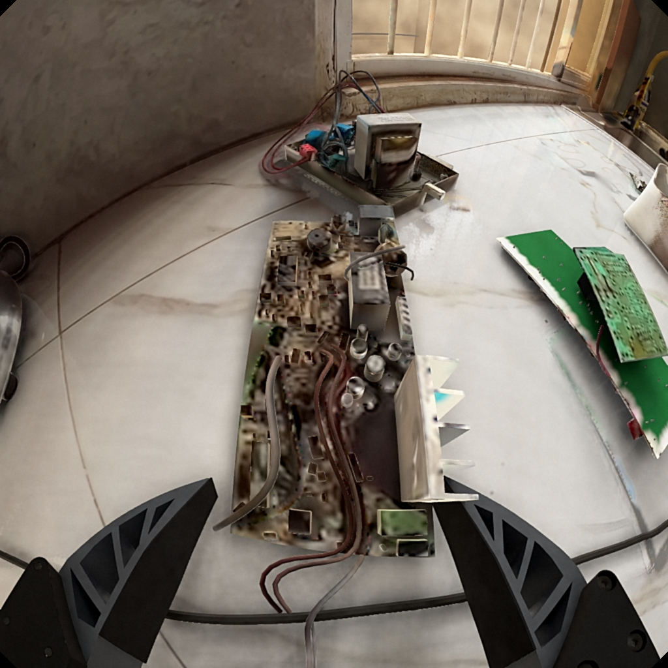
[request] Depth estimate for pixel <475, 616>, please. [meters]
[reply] 0.059 m.
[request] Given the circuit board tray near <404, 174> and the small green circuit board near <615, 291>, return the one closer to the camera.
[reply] The small green circuit board.
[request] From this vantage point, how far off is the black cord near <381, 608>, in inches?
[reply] 3.4 in.
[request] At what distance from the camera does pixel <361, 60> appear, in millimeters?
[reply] 259 mm.
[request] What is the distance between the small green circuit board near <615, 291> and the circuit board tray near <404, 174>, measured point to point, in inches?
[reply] 6.4 in.
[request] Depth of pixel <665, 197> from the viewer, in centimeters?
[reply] 15.7 cm.
